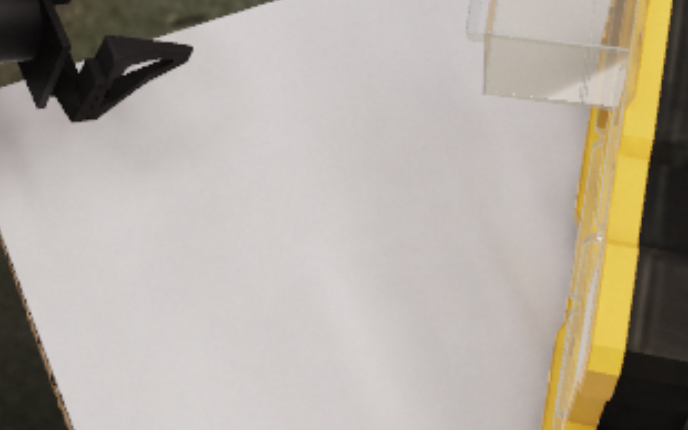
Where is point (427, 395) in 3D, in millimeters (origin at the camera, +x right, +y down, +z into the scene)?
(54, 117, 1388)

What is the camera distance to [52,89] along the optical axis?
4.500 feet

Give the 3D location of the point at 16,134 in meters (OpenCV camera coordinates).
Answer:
(-0.223, -0.055, 1.466)

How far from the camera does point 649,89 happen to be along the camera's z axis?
44.72 inches

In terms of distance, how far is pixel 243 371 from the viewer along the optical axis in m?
1.39

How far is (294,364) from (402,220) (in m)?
0.13

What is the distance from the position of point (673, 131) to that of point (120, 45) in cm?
39.3

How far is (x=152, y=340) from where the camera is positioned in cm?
139.9

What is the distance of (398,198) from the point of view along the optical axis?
4.771ft

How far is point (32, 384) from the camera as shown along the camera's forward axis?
2.08 m

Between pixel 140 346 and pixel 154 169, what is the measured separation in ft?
0.43

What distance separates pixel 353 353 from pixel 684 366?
1.224ft

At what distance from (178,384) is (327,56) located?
26.8cm

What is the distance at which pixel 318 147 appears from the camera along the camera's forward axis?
1470 mm

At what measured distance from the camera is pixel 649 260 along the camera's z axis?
1.09 meters

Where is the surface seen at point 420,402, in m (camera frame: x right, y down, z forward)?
(0.050, 0.121, 1.386)

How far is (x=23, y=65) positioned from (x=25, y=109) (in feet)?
0.28

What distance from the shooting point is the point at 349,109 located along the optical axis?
1485mm

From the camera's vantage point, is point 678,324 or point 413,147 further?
point 413,147
